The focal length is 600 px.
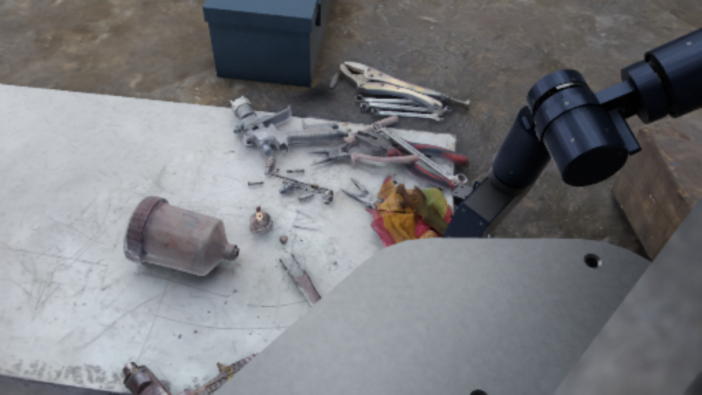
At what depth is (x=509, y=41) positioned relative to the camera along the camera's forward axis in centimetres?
124.8

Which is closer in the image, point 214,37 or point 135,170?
point 135,170

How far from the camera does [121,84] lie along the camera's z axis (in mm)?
1115

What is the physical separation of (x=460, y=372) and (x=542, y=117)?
0.329m

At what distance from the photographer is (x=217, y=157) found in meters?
1.004

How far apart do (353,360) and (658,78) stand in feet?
1.375

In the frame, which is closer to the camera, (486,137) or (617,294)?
(617,294)

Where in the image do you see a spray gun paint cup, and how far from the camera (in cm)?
[180,243], 79.9 cm

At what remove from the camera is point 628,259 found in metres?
0.429

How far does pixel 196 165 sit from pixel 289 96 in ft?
0.756

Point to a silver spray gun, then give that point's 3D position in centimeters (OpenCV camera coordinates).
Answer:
(255,128), at (-16.3, -11.8, 102.0)

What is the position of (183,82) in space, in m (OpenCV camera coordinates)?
(-0.316, -0.215, 1.124)

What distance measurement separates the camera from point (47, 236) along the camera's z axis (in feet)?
2.916

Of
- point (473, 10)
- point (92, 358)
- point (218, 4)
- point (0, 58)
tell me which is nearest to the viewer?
point (92, 358)

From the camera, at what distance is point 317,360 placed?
37.1cm

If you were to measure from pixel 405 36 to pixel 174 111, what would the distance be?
1.633 feet

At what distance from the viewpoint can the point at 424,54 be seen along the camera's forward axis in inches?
47.64

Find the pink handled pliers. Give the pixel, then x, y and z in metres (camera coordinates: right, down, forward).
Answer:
(336,152), at (-0.024, -0.075, 1.005)

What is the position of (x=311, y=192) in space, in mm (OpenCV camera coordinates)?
(-63, -8, 963)

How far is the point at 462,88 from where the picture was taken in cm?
114.8

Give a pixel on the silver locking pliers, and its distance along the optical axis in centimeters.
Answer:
(373, 81), 113.0 centimeters
